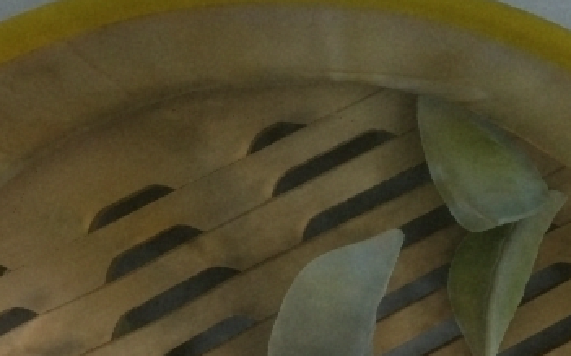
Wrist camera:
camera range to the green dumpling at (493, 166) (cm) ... 10.9
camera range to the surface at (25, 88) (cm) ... 11.6
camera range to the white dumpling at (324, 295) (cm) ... 8.9
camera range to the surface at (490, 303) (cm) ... 10.7
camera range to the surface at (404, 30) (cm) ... 10.3
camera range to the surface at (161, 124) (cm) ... 14.3
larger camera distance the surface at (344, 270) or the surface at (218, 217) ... surface at (218, 217)
